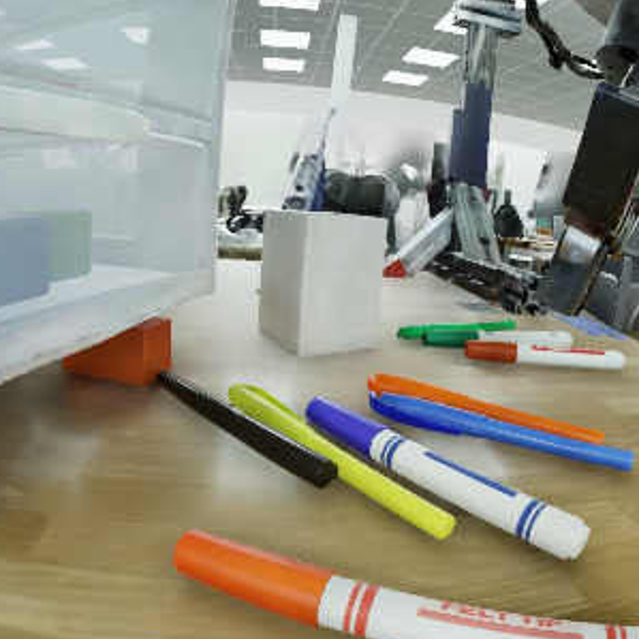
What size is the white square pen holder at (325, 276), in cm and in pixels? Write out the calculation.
Real size ≈ 9.5 cm
Opposite edges: (316, 354), (326, 211)
Apparent size = √((326 - 316)² + (354 - 211)²) = 143 px
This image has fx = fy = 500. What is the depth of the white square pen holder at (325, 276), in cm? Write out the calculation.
Depth = focal length · real size / apparent size = 500 · 9.5 / 143 = 33.2 cm
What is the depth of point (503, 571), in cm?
14.3
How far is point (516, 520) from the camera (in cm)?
15.5
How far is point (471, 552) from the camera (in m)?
0.152
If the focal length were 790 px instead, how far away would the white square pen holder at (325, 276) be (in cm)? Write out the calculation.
Depth = focal length · real size / apparent size = 790 · 9.5 / 143 = 52.5 cm
